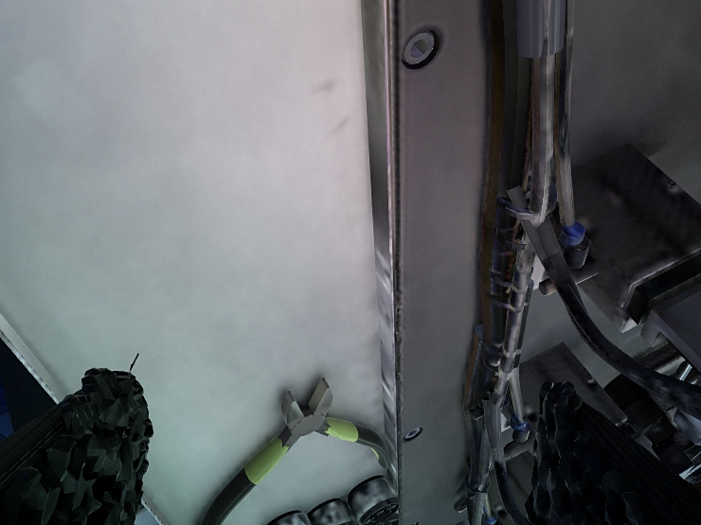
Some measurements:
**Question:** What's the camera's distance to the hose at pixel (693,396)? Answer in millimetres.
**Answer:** Roughly 248 mm.

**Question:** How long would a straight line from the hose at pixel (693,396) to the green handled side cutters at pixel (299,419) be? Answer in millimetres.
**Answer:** Just about 210 mm.

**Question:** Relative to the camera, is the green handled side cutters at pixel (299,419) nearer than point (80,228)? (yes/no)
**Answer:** no

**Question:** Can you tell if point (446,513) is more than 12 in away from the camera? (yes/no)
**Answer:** yes

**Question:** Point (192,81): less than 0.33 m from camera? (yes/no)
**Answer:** yes

